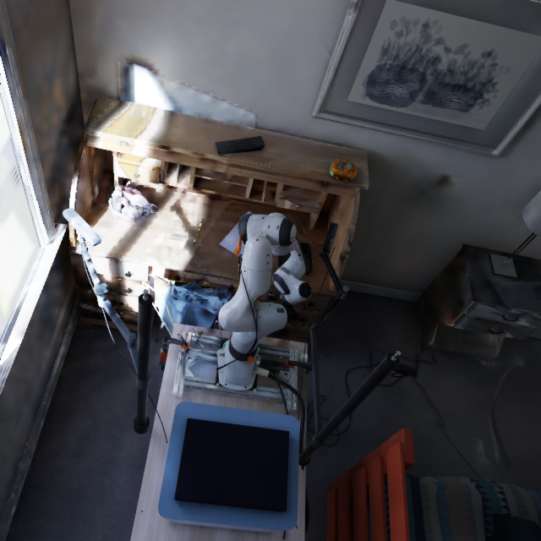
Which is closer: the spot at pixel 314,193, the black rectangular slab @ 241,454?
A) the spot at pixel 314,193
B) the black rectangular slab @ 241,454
B
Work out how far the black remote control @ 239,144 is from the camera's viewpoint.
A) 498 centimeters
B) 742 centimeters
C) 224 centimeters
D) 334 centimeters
C
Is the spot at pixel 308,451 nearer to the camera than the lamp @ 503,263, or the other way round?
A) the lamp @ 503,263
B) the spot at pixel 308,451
B
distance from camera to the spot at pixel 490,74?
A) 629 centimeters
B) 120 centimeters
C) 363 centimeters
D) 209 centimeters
D
